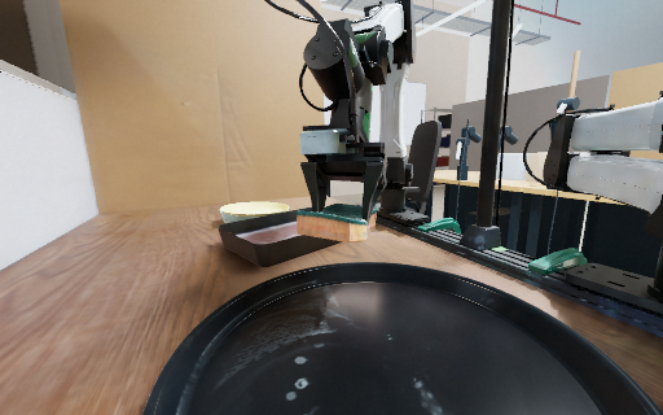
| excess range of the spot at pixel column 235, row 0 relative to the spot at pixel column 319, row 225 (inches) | 27.1 |
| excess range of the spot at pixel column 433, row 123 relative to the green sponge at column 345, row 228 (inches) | 61.2 |
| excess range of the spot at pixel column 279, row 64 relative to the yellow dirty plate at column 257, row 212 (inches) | 10.3 |
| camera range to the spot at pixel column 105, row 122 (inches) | 35.0 |
